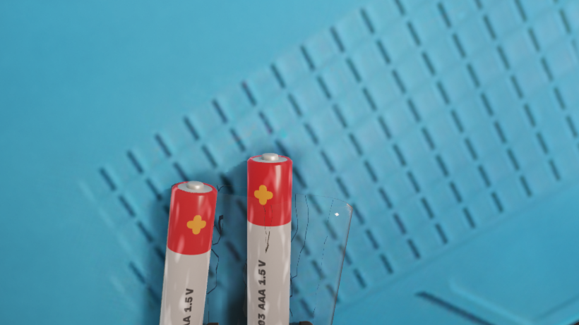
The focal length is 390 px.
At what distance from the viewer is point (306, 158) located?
9.7 cm

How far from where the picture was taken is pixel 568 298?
11.2 cm

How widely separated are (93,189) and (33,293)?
0.03 meters

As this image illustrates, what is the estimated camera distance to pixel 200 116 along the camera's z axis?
0.09 m

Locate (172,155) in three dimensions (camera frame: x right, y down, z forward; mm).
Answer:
(-28, -2, 93)

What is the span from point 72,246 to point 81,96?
0.04 m

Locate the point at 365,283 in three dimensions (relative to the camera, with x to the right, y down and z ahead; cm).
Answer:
(2.0, 3.1, 10.5)

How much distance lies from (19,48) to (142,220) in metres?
0.05

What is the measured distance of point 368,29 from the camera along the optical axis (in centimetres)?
9.2

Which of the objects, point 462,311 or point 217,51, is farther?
point 462,311

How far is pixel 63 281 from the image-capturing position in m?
0.10

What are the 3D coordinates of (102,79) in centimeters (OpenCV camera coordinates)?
(-4.3, -1.9, 8.8)

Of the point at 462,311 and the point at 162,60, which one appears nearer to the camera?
the point at 162,60

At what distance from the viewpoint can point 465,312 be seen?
110 mm

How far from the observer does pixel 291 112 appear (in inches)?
3.70

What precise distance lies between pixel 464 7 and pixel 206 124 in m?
0.07

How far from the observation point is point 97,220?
95 mm

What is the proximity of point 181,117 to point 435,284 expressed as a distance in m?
0.08

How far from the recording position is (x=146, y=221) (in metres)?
0.10

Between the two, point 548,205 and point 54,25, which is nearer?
point 54,25

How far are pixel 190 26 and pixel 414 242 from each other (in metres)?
0.08
